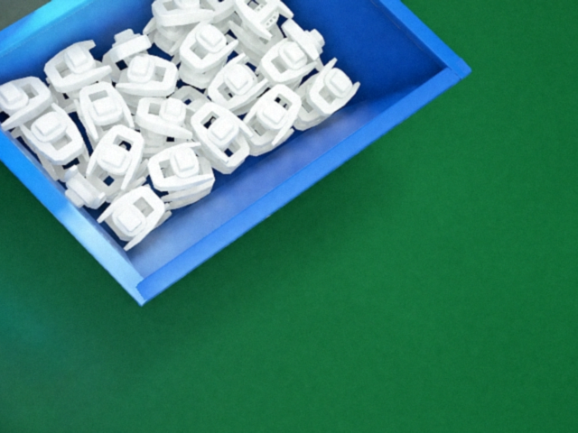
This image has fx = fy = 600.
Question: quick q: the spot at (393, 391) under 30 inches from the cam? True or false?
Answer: true

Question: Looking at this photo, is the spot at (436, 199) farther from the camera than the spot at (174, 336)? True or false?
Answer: true

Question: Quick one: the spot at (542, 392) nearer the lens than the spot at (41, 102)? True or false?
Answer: false

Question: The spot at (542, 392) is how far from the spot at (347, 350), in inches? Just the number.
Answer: 4.7

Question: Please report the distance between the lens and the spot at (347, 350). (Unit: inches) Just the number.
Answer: 13.2

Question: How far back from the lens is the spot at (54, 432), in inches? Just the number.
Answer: 11.6

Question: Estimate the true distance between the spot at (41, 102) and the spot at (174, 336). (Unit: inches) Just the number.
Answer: 5.5

